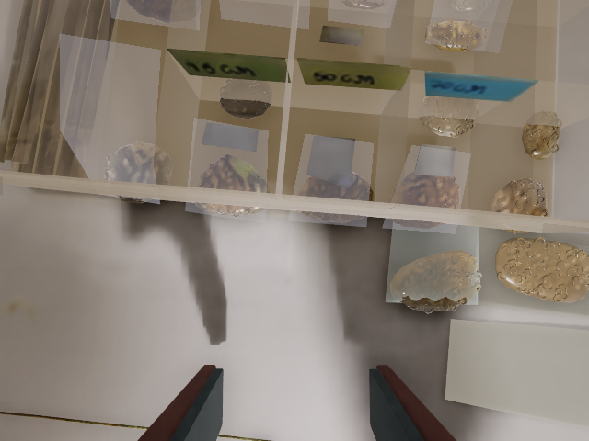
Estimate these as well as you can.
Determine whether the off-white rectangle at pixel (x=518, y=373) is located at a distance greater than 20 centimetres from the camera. no
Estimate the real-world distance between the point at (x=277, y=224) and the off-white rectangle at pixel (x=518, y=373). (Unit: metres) 0.12 metres
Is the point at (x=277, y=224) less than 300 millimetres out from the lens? yes
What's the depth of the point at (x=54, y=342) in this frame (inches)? 5 inches
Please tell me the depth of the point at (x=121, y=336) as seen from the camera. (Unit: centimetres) 12 centimetres
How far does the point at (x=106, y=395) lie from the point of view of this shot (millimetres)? 123 millimetres
